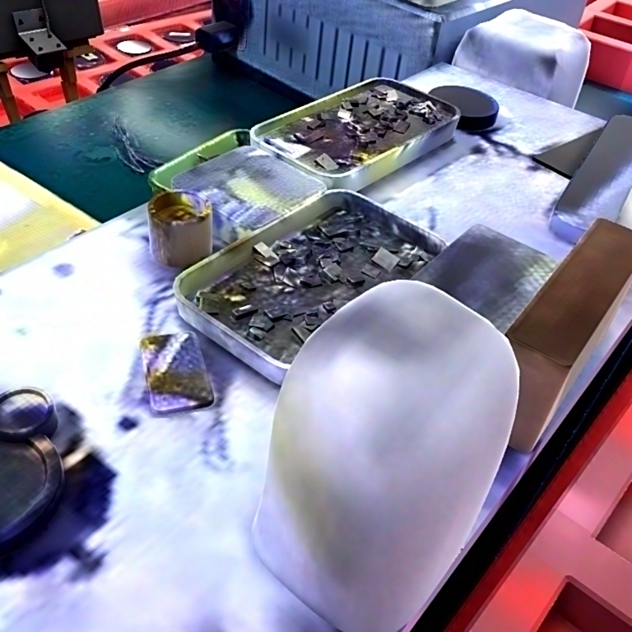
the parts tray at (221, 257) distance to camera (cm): 26.3
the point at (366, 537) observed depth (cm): 14.4
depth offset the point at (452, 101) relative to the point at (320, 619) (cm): 22.0
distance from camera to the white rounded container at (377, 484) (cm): 13.7
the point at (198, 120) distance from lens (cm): 52.8
